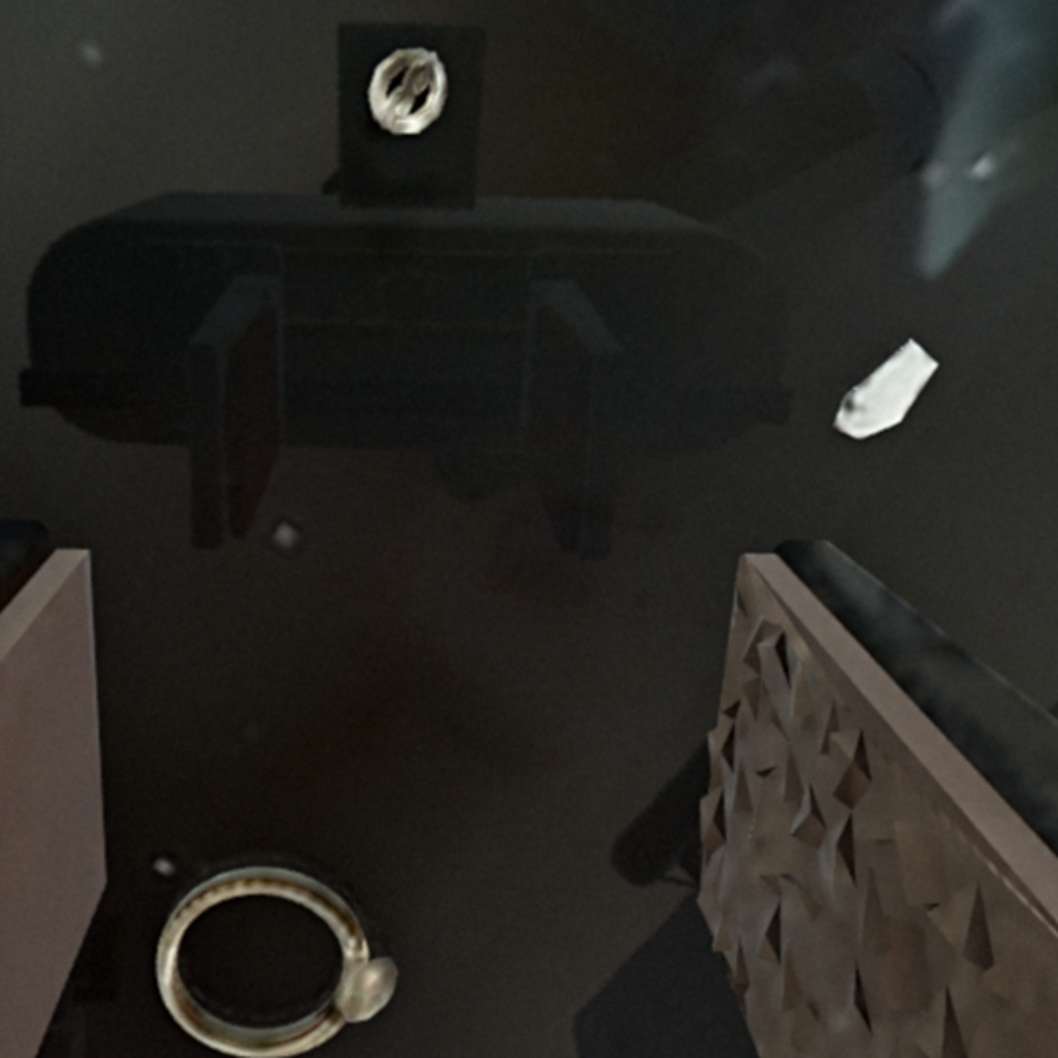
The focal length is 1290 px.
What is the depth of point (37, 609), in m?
0.071
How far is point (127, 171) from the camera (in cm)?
11.4
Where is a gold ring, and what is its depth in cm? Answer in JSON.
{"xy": [348, 1006], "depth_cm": 13.2}
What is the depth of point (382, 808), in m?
0.133
